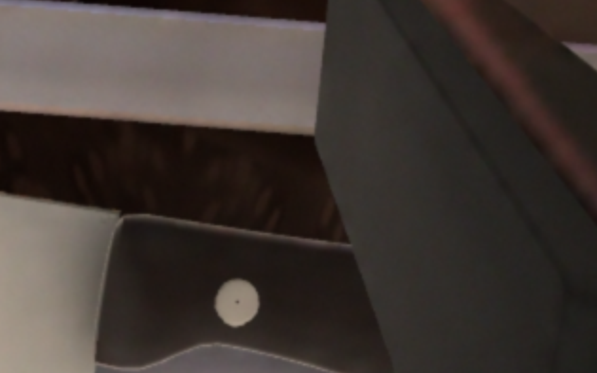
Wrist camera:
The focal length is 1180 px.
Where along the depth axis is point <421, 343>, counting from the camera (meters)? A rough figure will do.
0.07 meters.
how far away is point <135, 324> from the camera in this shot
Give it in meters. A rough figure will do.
0.15 meters.
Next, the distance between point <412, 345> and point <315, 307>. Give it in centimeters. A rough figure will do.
8 centimeters.
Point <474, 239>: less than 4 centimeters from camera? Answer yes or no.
No.
